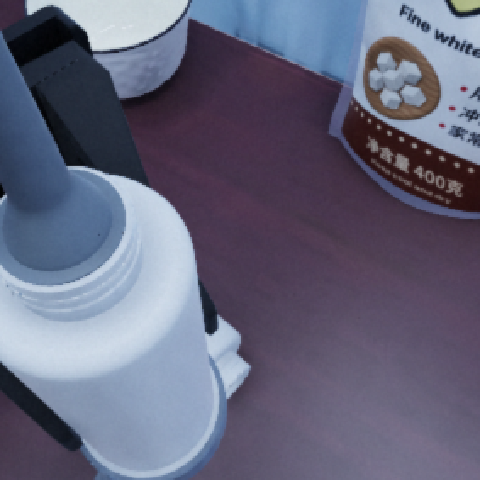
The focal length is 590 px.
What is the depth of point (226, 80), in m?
0.45
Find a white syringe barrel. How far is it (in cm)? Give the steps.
Pixel: (139, 333)
Edges: (33, 391), (189, 237)
Size in the image = sqrt((189 - 33)**2 + (391 - 237)**2) = 219 px
Physical size ~ 4.1 cm
Depth = focal length * physical size / size in the image = 590 * 4.1 / 219 = 11.0 cm
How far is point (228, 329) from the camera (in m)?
0.31
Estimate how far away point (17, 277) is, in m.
0.09
